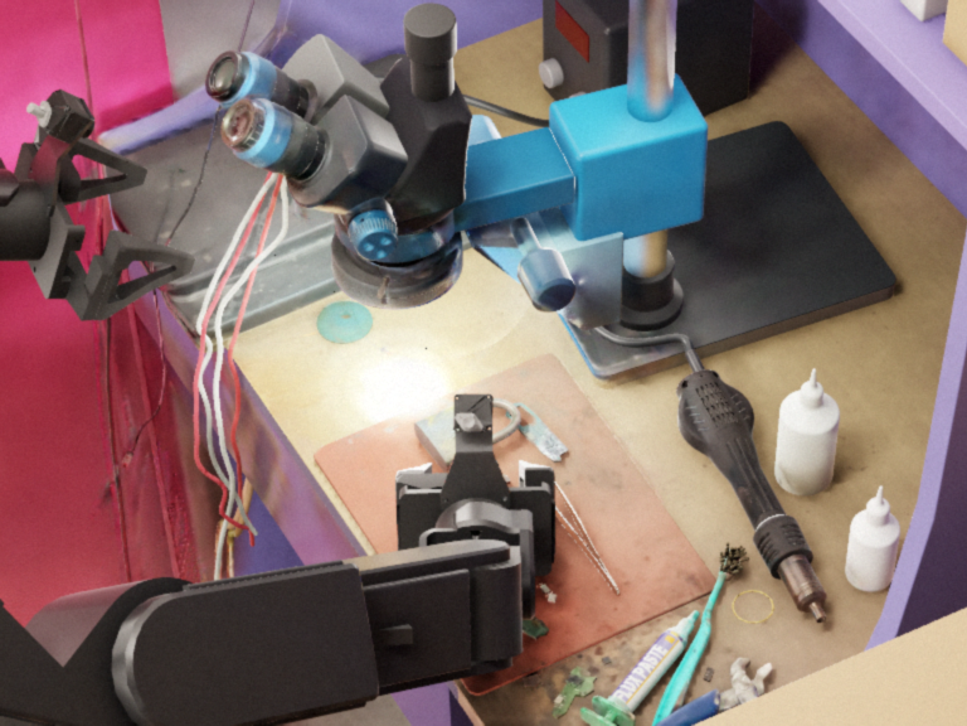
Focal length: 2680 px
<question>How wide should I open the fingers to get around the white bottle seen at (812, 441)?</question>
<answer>0.04 meters.</answer>
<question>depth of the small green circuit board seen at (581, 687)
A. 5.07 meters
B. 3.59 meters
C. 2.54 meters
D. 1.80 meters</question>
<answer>D.</answer>
